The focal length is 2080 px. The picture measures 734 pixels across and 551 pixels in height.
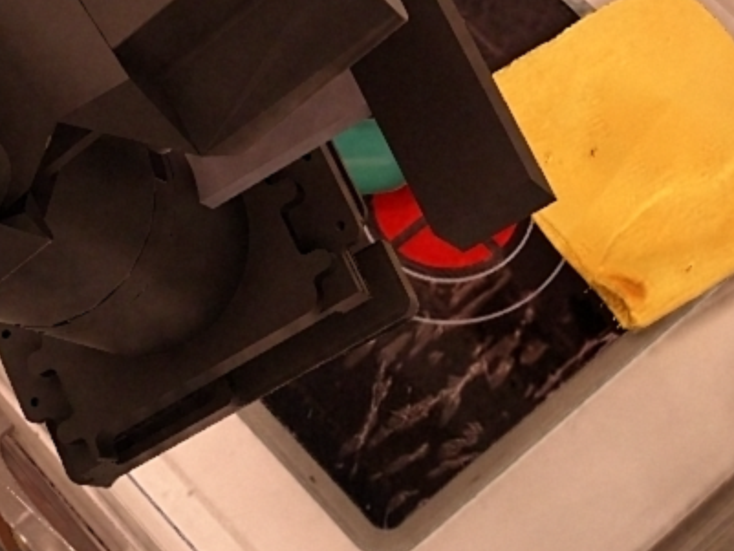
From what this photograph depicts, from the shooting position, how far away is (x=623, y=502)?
0.681m

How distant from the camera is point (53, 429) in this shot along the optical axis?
1.772 ft

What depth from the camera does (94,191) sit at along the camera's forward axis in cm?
43.1

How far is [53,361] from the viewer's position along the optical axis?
0.524 metres

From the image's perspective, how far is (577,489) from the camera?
0.682m

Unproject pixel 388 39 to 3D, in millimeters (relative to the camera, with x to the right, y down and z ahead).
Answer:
(5, -54, 474)

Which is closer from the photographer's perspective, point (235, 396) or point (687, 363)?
point (235, 396)

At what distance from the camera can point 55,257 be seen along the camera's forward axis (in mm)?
428

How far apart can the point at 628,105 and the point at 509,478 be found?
14.0cm

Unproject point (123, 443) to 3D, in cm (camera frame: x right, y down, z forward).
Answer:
(-6.3, 4.3, 53.5)

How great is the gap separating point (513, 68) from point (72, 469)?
0.864ft

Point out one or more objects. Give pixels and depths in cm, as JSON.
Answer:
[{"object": "yellow cloth", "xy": [665, 108], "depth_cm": 72.8}]

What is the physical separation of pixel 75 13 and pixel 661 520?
345 mm

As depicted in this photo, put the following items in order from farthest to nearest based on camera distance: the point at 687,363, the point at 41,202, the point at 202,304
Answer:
1. the point at 687,363
2. the point at 202,304
3. the point at 41,202

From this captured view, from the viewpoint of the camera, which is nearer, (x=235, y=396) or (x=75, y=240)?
(x=75, y=240)

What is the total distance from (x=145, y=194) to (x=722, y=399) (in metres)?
0.299

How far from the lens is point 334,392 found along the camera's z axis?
68.9cm

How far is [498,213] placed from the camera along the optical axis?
1.545ft
